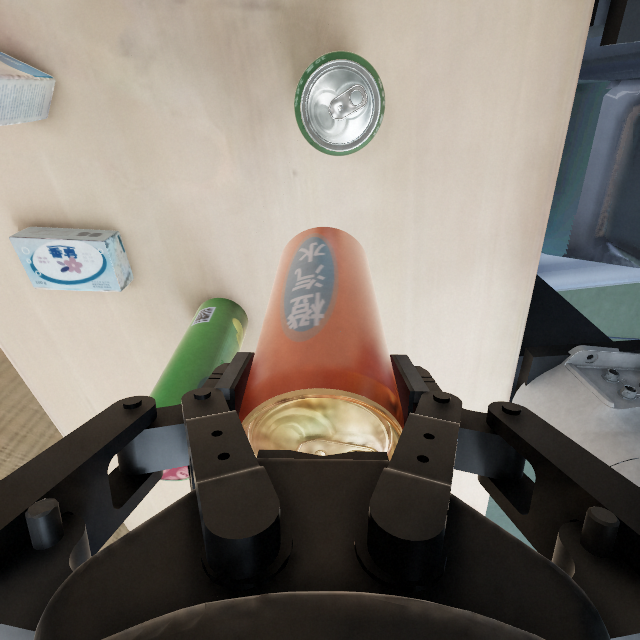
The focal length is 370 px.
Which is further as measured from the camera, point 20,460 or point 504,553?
point 20,460

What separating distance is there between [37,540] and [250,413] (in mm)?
54

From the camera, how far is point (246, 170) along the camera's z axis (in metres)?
0.38

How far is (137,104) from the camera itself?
0.35 metres

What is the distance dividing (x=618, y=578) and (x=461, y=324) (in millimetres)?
438

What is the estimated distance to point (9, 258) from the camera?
439 mm

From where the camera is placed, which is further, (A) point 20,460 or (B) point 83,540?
(A) point 20,460

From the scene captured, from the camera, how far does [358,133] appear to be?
0.872 feet

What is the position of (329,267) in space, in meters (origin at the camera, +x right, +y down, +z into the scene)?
(0.004, -0.024, 0.171)

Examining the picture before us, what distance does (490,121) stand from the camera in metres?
0.36

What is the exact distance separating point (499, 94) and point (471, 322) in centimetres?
25.3

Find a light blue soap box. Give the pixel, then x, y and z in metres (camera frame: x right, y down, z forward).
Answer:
(58,253), at (-0.279, -0.071, 0.398)

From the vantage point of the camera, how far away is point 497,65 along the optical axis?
33.5 centimetres

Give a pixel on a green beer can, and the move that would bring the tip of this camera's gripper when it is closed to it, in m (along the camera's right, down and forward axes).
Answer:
[336,97], offset (0.010, -0.174, 0.096)

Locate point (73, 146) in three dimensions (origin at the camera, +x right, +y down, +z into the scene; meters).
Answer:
(-0.248, -0.174, 0.374)

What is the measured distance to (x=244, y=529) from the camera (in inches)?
2.19

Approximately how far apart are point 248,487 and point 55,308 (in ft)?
1.73

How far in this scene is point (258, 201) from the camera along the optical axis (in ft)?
1.32

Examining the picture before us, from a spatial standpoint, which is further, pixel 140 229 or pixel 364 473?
pixel 140 229
